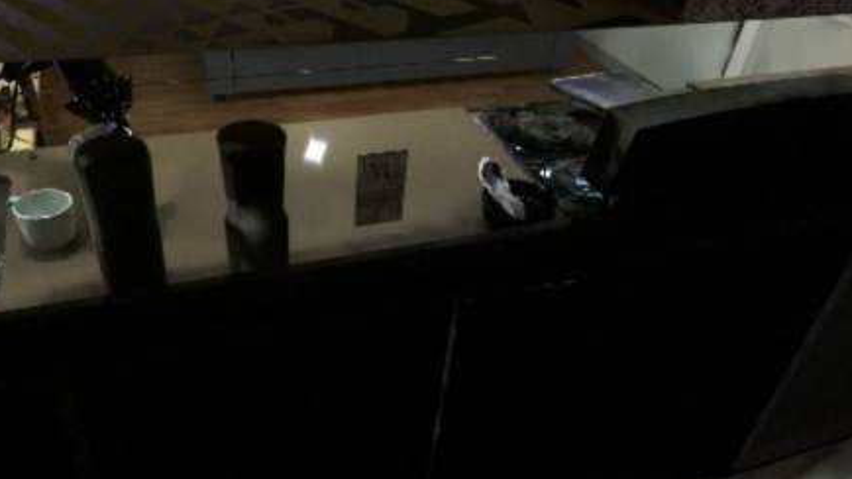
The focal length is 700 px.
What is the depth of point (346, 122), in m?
1.63
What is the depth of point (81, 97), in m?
1.11
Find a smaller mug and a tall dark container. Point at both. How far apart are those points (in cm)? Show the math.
Smaller mug: at (50, 226), depth ≈ 114.4 cm
Tall dark container: at (252, 230), depth ≈ 106.3 cm
Gap in the image plane ≈ 34.5 cm
Depth gap = 114.4 - 106.3 = 8.1 cm
Straight-line distance = sqrt(gap in the image plane^2 + depth gap^2) = sqrt(34.5^2 + 8.1^2) = 35.4 cm
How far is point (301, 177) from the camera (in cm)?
141.9
